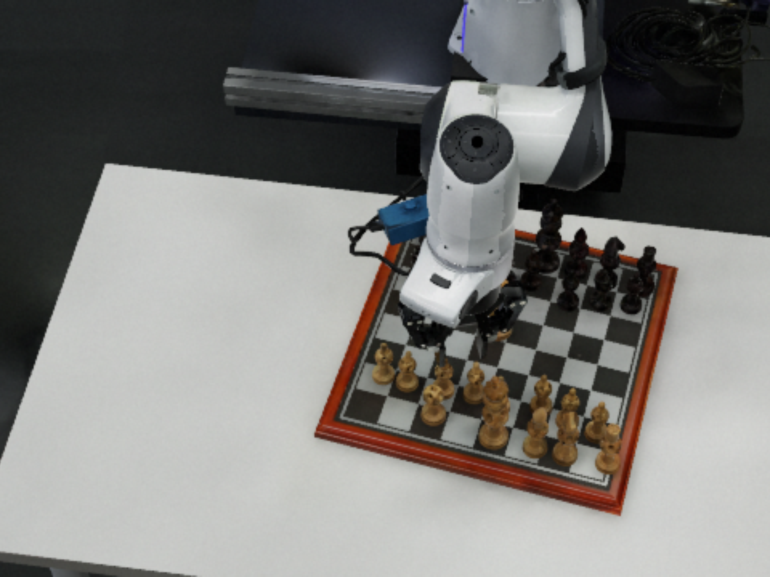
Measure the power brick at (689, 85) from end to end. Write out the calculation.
True span ≈ 9.6 cm
Edge pixels: (654, 82), (723, 89)
Apparent span = sqrt((723 - 654)^2 + (89 - 82)^2) = 69 px
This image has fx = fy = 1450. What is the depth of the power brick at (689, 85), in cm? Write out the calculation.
Distance from the camera = focal length * true span / apparent span = 1450 * 9.6 / 69 = 201.7 cm
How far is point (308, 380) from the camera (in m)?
1.775
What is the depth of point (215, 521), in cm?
165.4
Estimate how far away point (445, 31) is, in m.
2.075
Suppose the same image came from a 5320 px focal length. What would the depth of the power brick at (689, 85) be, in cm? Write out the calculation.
Distance from the camera = focal length * true span / apparent span = 5320 * 9.6 / 69 = 740.2 cm
